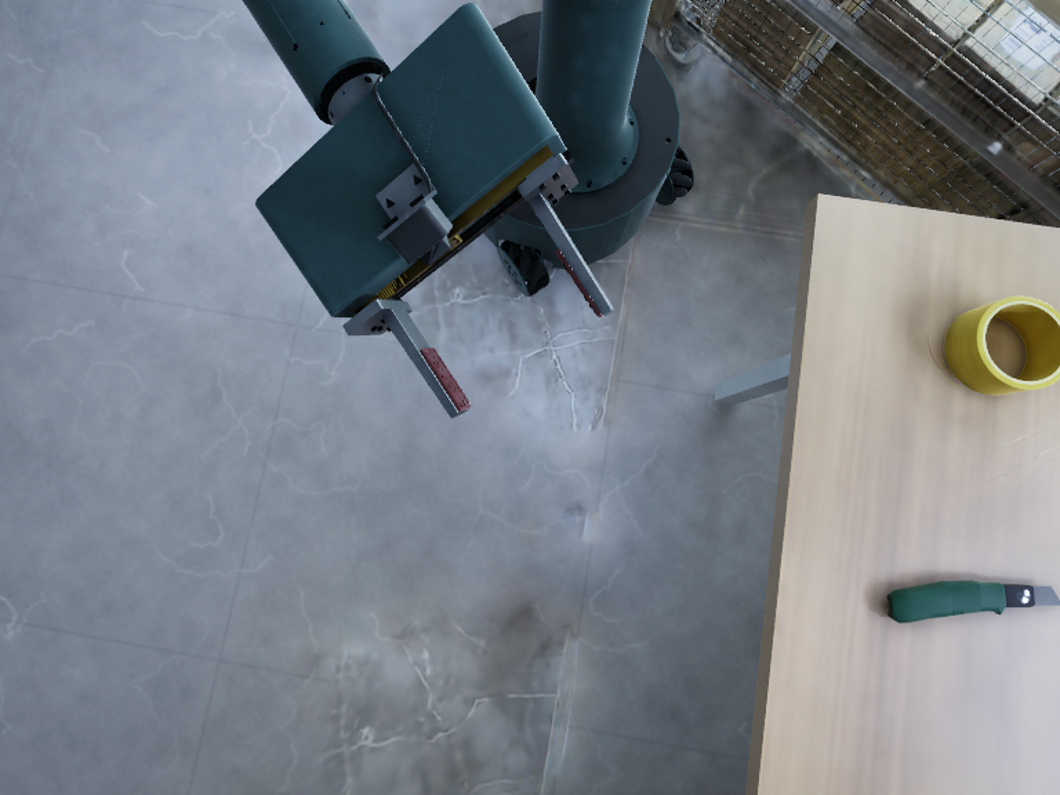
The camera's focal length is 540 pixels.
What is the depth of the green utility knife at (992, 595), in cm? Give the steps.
True size ≈ 16.2 cm
Edges: (889, 605), (1052, 590)
Size in pixels = √((1052 − 889)² + (605 − 590)²) = 164 px
Depth = focal length × true size ÷ size in pixels = 540 × 16.2 ÷ 164 = 53.3 cm
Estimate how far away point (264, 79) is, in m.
1.418
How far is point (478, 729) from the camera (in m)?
1.217
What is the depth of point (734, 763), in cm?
120.5
